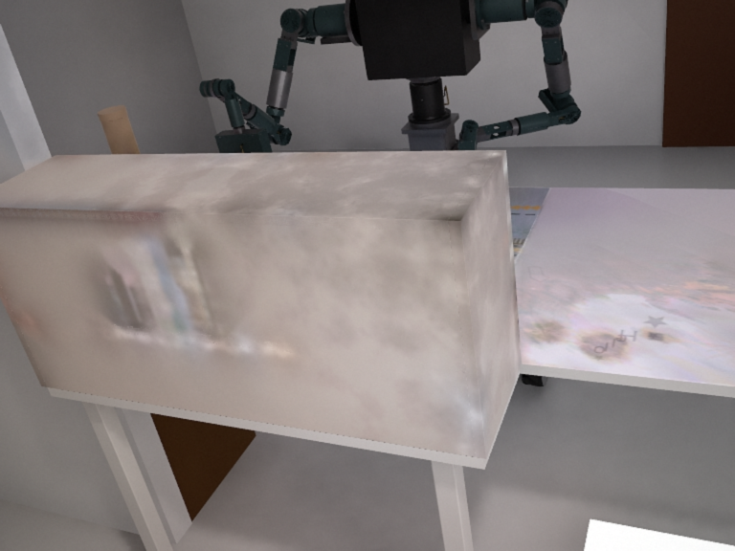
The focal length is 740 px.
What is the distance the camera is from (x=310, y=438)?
55.08 inches

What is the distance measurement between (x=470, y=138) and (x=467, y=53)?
10.13 inches

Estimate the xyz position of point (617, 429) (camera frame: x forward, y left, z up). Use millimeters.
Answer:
(2276, -770, -473)

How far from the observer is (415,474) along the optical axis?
88.27 inches

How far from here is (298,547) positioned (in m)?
2.070

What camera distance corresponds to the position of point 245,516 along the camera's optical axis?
2206 mm

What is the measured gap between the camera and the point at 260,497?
2.262m

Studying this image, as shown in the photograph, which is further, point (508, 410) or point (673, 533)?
point (508, 410)

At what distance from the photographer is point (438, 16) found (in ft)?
6.801

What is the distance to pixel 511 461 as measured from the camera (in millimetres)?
2227

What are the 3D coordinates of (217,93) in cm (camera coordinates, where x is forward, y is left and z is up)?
(204.5, 41.4, 50.4)

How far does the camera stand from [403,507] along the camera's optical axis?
213.7 centimetres

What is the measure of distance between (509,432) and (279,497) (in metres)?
0.743

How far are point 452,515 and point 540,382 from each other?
1100mm

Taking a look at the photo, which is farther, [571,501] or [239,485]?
[239,485]

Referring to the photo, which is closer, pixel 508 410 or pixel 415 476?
pixel 415 476

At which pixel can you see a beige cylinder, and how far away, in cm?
(117, 138), 193.0 cm

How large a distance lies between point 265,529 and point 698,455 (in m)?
1.267
